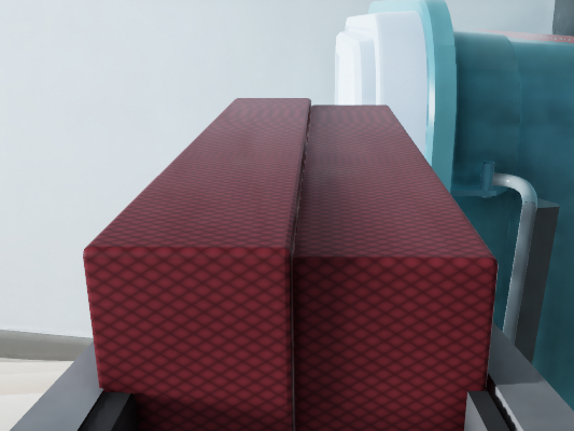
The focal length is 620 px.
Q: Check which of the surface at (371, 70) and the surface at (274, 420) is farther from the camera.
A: The surface at (371, 70)
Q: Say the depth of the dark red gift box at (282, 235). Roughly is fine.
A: Roughly 6 centimeters
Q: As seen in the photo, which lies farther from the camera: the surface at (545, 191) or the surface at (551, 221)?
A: The surface at (545, 191)
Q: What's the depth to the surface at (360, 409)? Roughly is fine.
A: Roughly 6 centimeters
